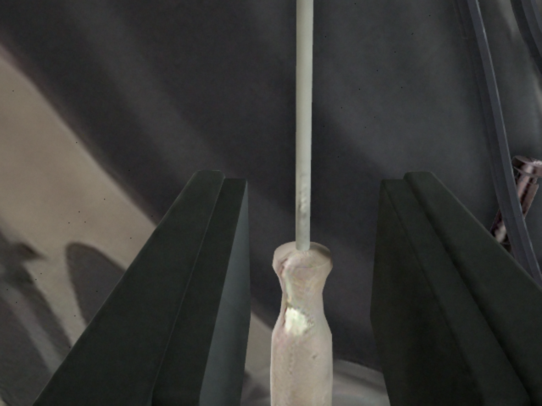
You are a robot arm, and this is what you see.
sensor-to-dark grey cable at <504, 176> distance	10.4 cm
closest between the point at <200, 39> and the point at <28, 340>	the point at <200, 39>
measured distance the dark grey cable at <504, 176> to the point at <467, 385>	7.8 cm
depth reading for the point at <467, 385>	3.5 cm
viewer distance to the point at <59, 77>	10.5 cm
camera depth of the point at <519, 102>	11.1 cm
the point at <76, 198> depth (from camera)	11.5 cm
